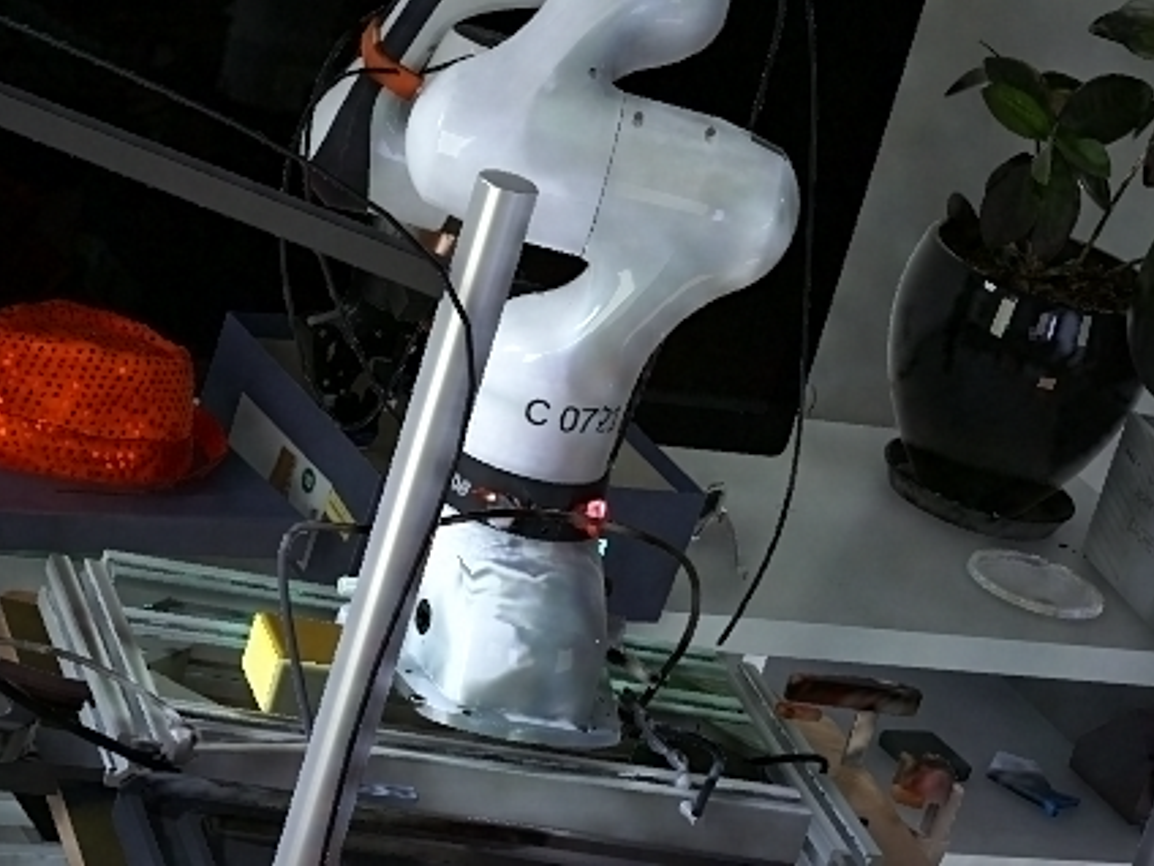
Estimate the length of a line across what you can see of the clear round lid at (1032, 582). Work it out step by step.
Real span ≈ 11.9 cm
Edge pixels: (969, 561), (1101, 605)
Span in pixels = sqrt((1101 - 969)^2 + (605 - 561)^2) = 139 px
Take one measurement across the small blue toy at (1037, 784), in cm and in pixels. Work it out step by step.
Real span ≈ 8.5 cm
Edge pixels: (993, 759), (1072, 805)
Span in pixels = sqrt((1072 - 993)^2 + (805 - 759)^2) = 91 px
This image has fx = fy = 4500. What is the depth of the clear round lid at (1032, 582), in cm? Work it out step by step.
Depth = focal length * real span / span in pixels = 4500 * 11.9 / 139 = 385.3 cm
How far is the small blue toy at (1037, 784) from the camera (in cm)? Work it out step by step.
Depth = focal length * real span / span in pixels = 4500 * 8.5 / 91 = 420.3 cm
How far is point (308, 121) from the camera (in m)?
3.206
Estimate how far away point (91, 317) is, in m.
3.411
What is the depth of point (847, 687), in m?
3.078
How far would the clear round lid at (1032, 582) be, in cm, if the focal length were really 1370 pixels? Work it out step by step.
Depth = focal length * real span / span in pixels = 1370 * 11.9 / 139 = 117.3 cm
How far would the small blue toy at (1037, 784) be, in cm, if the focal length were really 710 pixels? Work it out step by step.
Depth = focal length * real span / span in pixels = 710 * 8.5 / 91 = 66.3 cm
